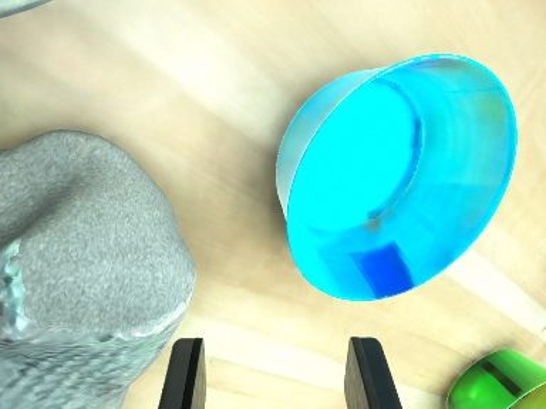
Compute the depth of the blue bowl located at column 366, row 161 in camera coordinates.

Approx. 21.6 cm.

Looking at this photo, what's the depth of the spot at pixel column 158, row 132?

Approx. 17.1 cm.

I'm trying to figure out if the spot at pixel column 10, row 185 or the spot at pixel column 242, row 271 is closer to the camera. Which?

The spot at pixel column 10, row 185.

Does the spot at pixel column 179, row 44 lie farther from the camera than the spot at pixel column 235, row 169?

No.

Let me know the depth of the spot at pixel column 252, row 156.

Approx. 19.3 cm.

